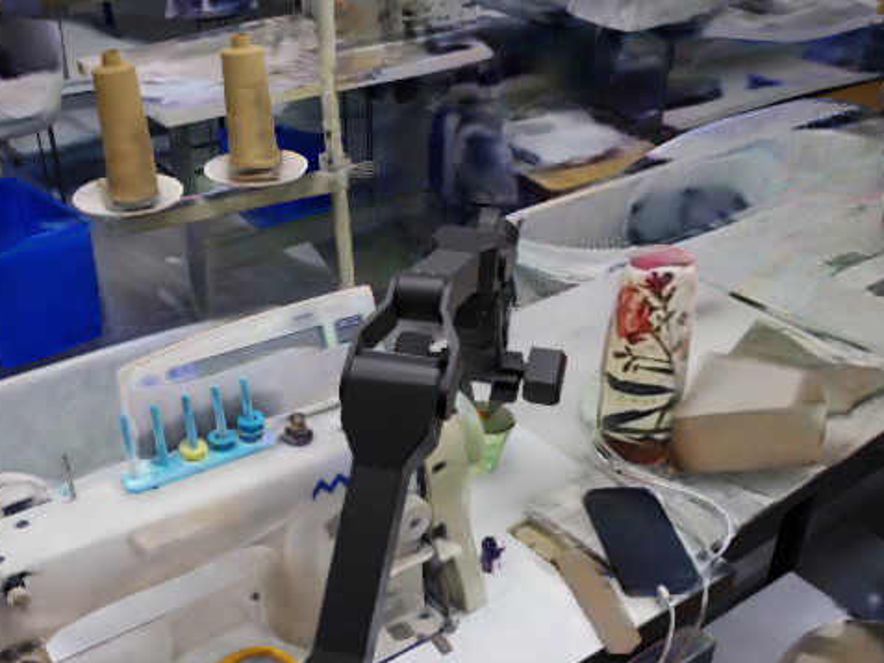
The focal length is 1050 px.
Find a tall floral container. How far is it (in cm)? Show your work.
Location: (644, 376)
Endpoints: (602, 349), (688, 359)
Apparent span = sqrt((688 - 602)^2 + (359 - 349)^2) = 87 px
Real span: about 9.4 cm
Distance = focal length * real span / apparent span = 1050 * 9.4 / 87 = 113.4 cm
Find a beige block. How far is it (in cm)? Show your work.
Location: (727, 423)
Endpoints: (675, 411), (826, 411)
Apparent span = 826 - 675 = 151 px
Real span: about 17.4 cm
Distance = focal length * real span / apparent span = 1050 * 17.4 / 151 = 121.0 cm
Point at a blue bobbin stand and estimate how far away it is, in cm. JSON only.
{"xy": [145, 473], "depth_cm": 83.8}
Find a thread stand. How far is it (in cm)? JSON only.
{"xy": [134, 217], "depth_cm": 106.7}
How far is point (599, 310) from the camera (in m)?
1.538
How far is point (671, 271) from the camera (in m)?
1.075
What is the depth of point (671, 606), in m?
1.011
